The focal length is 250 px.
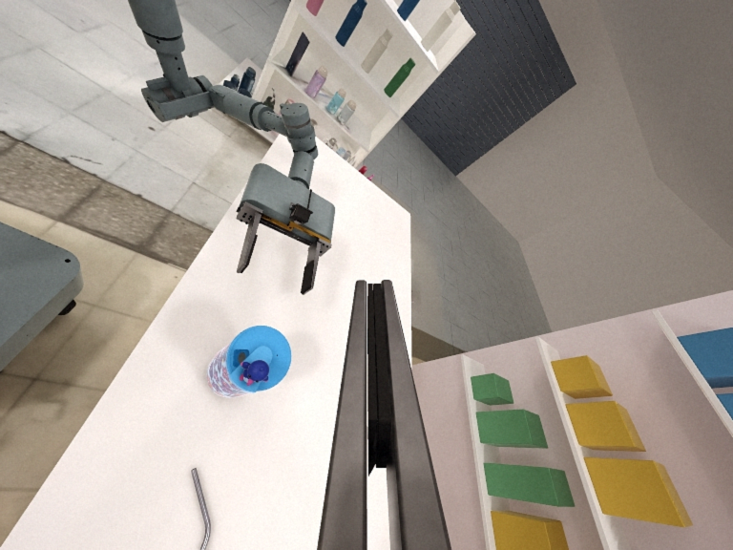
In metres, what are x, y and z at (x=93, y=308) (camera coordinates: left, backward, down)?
(1.137, -1.045, 0.141)

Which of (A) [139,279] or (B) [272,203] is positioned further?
(A) [139,279]

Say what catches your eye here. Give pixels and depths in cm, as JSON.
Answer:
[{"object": "light blue lid", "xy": [263, 362], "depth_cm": 27.5}, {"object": "silver metal straw", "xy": [198, 488], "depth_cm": 31.7}]

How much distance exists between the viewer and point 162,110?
0.544 m

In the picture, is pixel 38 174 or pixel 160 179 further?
pixel 160 179

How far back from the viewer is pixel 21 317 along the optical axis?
0.695 meters

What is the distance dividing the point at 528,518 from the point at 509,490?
9.1 cm

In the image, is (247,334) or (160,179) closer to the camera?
(247,334)

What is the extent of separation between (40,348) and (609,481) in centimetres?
206.1

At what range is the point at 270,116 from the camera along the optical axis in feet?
1.692

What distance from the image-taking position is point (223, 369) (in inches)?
11.94

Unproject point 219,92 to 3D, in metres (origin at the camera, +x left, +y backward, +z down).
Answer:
(0.332, -0.569, -0.414)

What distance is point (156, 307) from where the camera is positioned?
1.182 metres

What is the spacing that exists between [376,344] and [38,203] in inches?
68.76

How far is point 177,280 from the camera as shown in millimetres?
1284

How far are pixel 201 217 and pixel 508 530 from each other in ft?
6.948

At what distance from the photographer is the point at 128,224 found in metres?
1.247

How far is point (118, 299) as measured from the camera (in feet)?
3.638
